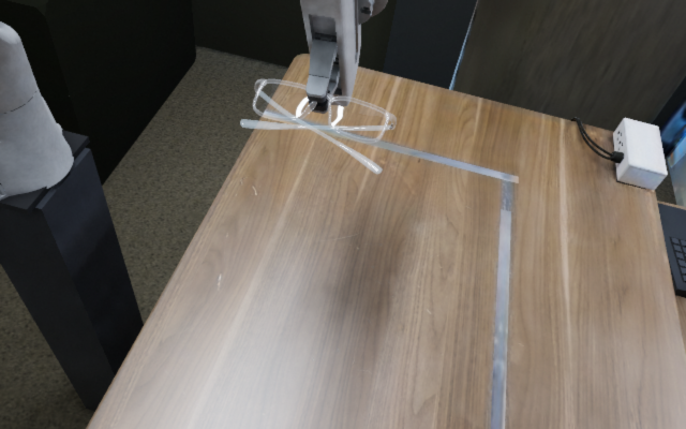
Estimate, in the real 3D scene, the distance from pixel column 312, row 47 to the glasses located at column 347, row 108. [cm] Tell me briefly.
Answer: It comes to 6.2 cm.
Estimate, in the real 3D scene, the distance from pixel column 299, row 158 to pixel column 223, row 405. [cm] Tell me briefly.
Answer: It comes to 44.6 cm.
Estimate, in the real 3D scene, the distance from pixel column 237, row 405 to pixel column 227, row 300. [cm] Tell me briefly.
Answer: It comes to 14.9 cm.
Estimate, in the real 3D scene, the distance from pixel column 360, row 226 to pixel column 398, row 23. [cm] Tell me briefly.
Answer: It comes to 160.1 cm.
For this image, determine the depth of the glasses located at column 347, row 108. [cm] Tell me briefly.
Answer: 50.3 cm, roughly.
